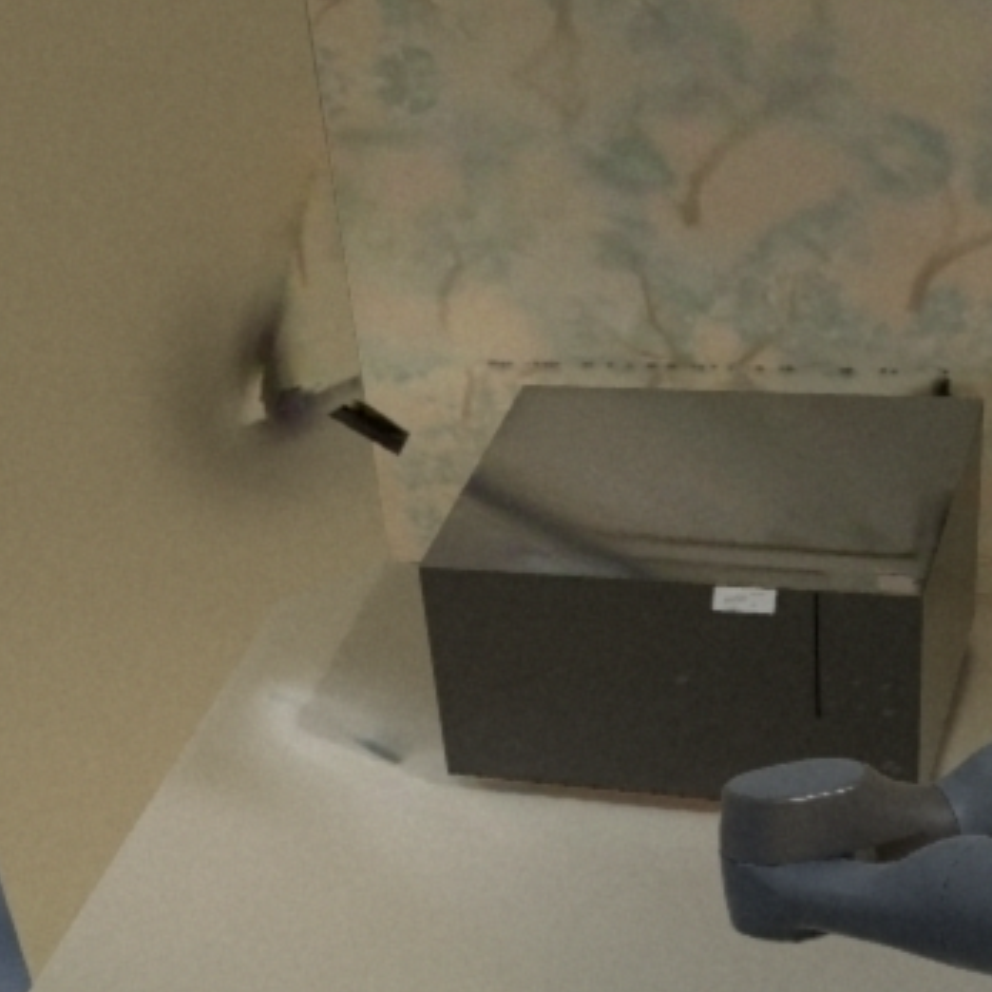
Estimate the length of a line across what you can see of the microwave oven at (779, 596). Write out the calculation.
Real size ≈ 57.0 cm
Opposite edges: (421, 586), (974, 602)
Size in pixels = √((974 − 421)² + (602 − 586)²) = 553 px
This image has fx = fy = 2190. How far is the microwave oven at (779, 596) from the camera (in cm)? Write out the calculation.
Depth = focal length × real size / size in pixels = 2190 × 57.0 / 553 = 225.7 cm
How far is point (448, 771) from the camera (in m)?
2.32
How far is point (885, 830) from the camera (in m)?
1.51
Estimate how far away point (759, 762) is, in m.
2.16
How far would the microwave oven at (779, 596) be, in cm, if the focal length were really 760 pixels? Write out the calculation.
Depth = focal length × real size / size in pixels = 760 × 57.0 / 553 = 78.3 cm
